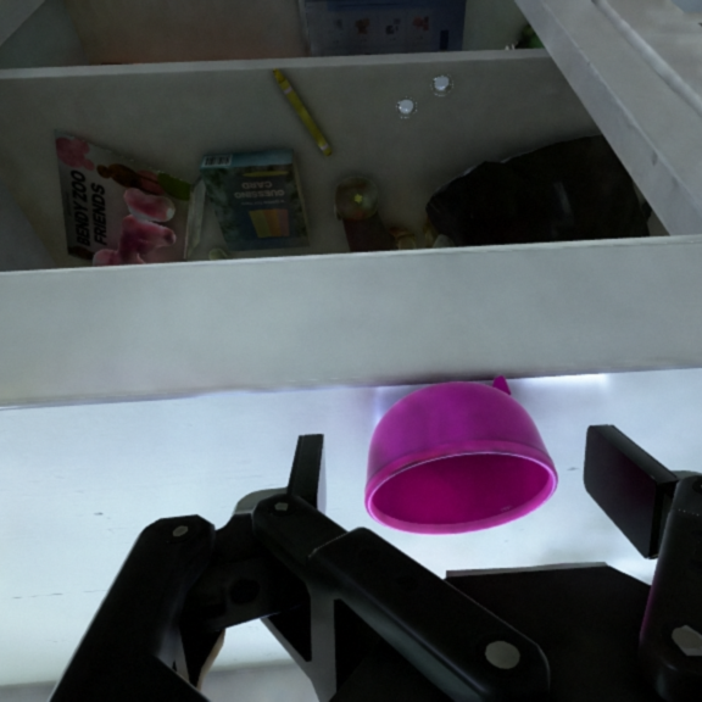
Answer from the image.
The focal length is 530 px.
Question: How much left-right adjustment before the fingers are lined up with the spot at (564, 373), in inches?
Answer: right by 1.5 in

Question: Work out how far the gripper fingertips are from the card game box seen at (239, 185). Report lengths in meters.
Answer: 0.427 m

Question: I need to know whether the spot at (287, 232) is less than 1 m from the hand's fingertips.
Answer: yep

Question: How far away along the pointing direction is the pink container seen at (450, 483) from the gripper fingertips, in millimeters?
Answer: 15 mm

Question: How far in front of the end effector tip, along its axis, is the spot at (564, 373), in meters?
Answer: 0.007 m

